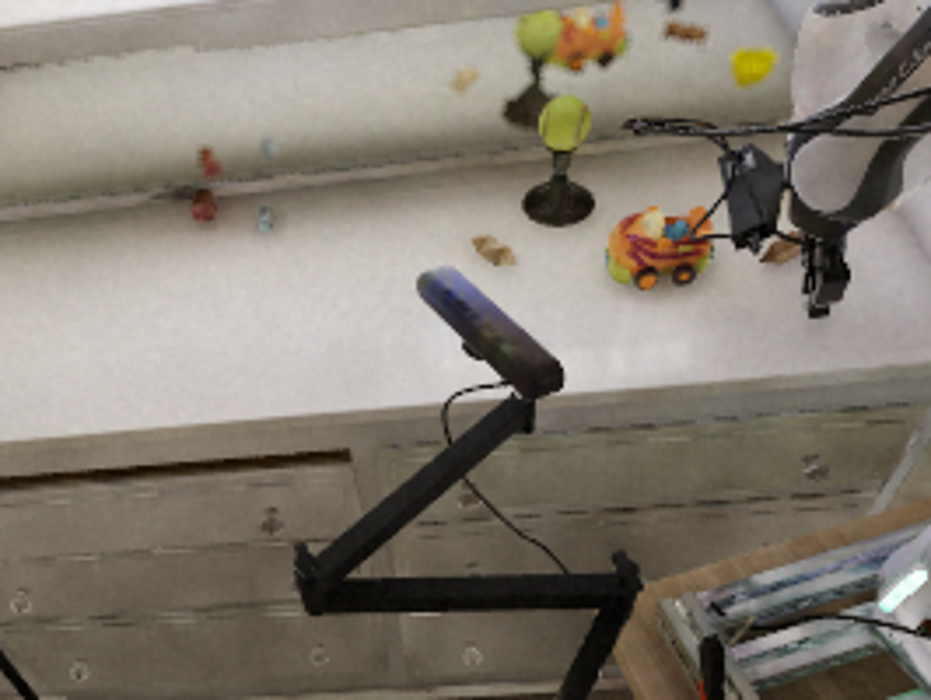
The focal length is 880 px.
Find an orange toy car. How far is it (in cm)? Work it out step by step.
Pixel: (673, 253)
Edges: (606, 248), (713, 248)
Apparent span = 713 - 606 = 107 px
True span ≈ 12.2 cm
Depth = focal length × true span / apparent span = 880 × 12.2 / 107 = 100.3 cm
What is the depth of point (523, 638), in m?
1.490
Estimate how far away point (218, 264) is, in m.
1.202
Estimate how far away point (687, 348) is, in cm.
101.3
